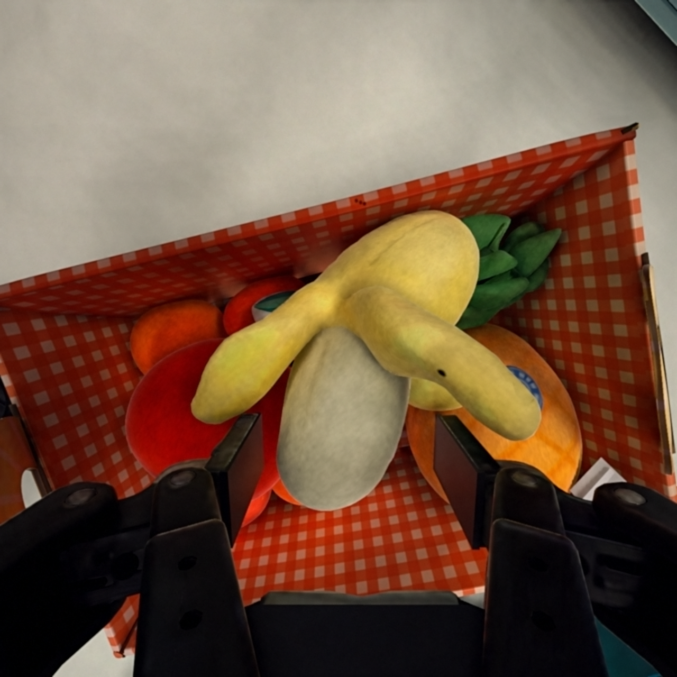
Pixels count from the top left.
Prompt: Which one's nearer, the spot at [639, 628] or the spot at [428, 110]?
Response: the spot at [639, 628]

Prompt: Estimate how far the yellow plush toy at [348, 401] lies from the spot at [639, 628] in the physical scene. Report lengths in centimetres.
Response: 7 cm

Prompt: By what amount is the spot at [191, 266] deeper than the yellow plush toy at [348, 401], in centimetres?
Response: 4 cm

Prompt: Which is nearest the camera out of the spot at [268, 452] and the spot at [62, 41]?
Response: the spot at [268, 452]

Prompt: The spot at [589, 377] and the spot at [286, 87]: distance, in centimetres?
Response: 23 cm

